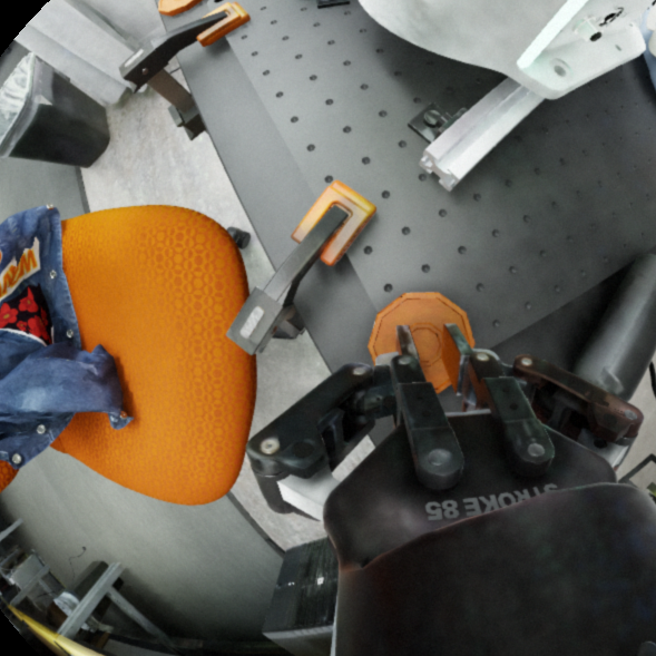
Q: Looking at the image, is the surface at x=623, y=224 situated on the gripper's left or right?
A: right
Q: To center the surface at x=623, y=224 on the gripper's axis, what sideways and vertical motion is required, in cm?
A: 16 right; 8 up
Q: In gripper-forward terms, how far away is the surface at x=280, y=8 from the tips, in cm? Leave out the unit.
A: 9
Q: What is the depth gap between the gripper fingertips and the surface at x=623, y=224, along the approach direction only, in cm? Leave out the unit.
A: 4
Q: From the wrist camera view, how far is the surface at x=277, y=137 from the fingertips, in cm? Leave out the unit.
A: 17
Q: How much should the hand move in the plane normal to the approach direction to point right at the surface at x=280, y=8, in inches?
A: 4 left; 10 up
